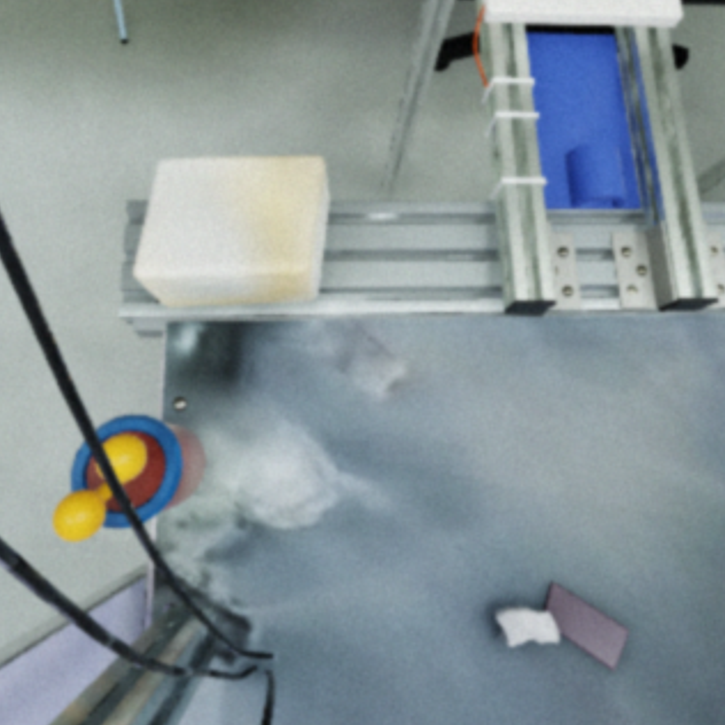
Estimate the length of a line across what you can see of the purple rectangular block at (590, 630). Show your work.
True size ≈ 5.8 cm
Endpoints: (544, 601), (621, 650)
Size in the image = √((621 − 544)² + (650 − 601)²) = 91 px
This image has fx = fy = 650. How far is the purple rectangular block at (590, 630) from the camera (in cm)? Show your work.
Depth = focal length × true size ÷ size in the image = 650 × 5.8 ÷ 91 = 41.4 cm
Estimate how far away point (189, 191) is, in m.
0.42
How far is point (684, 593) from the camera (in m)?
0.44
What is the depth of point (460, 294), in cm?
49.7
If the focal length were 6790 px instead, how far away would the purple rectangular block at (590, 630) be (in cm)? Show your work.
Depth = focal length × true size ÷ size in the image = 6790 × 5.8 ÷ 91 = 432.8 cm
